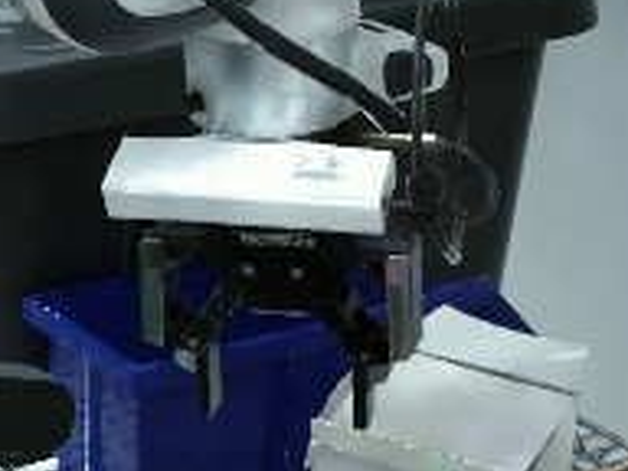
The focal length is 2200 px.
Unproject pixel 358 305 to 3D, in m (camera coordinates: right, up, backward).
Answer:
(0.023, -0.036, -1.140)

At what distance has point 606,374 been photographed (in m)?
2.396

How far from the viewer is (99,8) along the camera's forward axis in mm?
978

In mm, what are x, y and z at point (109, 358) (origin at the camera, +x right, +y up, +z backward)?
(-123, -74, -1326)

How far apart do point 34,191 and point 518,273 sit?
115.8cm

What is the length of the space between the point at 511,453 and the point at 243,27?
0.380m

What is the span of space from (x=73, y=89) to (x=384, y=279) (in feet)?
1.051

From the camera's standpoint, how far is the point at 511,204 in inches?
65.50

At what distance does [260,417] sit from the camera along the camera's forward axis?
139.4 centimetres

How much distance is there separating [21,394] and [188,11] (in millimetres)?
248

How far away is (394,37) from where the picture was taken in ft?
3.622

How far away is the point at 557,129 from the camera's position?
2.379 m

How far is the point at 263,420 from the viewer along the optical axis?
1397 mm

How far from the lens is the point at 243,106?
41.66 inches

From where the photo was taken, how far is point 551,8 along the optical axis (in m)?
1.564

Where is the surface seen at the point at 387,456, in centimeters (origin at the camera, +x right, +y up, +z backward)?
(4.0, -12.1, -120.1)

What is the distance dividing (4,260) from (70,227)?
1.87 inches
